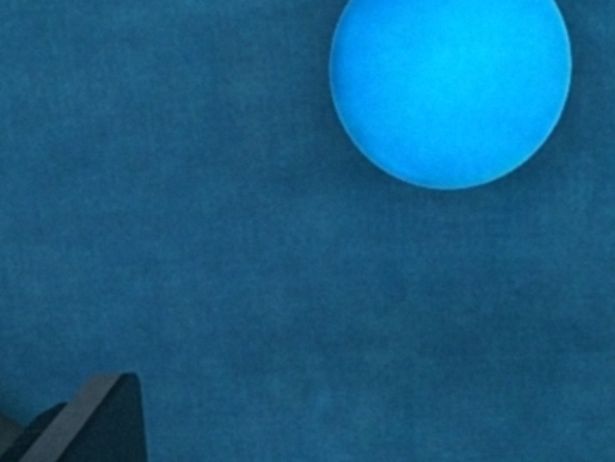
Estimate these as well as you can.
- How far do you reckon the blue ball at column 421, row 86 is from the surface at column 106, row 405? I need it in mm. Answer in JSON.
- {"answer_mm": 110}
- How far does the blue ball at column 421, row 86 lie from the point of view of this shot? I need it in mm. Answer in JSON.
- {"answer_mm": 200}
- Estimate the camera's range to the surface at column 445, row 187. I need it in mm. Answer in JSON.
- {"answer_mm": 226}
- Measure how much further back the surface at column 450, row 186 is relative to the surface at column 106, row 405. I need it in mm. Answer in JSON.
- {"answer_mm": 94}
- Depth of the surface at column 79, row 416 from the viewer? I need it in mm. Answer in JSON.
- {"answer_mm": 126}
